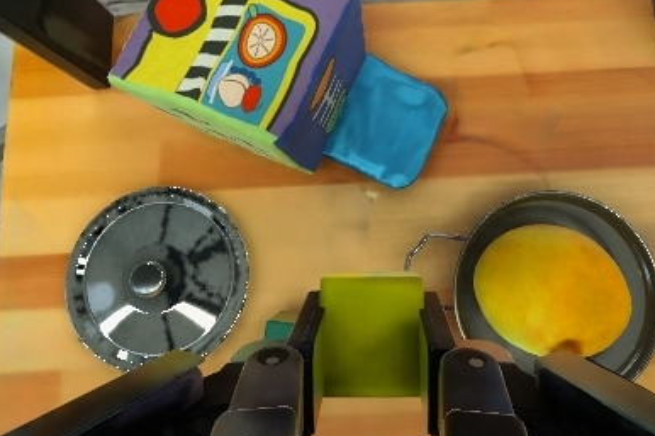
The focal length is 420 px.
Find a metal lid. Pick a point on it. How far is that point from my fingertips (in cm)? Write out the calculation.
Where the fingertips would meet: at (372, 327), depth ≈ 13.2 cm
Metal lid: at (129, 255), depth ≈ 22.9 cm
Ahead = object depth − fingertip depth = 22.9 − 13.2 = 9.7 cm
Right of the fingertips ≈ -13.2 cm
Down from the fingertips ≈ -0.3 cm
Distance = √(ahead² + right² + down²) = √(9.7² + (-13.2)² + (-0.3)²) = 16.4 cm
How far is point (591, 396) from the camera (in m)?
0.072
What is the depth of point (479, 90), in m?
0.248
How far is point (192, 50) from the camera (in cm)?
16.6
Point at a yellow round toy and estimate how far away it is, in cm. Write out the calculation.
Position in the image: (537, 285)
Edges: (505, 339), (598, 246)
Size in the image = √((598 − 505)² + (339 − 246)²) = 132 px
Physical size ≈ 5.8 cm
Depth = focal length × physical size ÷ size in the image = 420 × 5.8 ÷ 132 = 18.5 cm
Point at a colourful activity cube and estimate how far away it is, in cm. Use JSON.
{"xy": [297, 73], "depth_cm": 16.3}
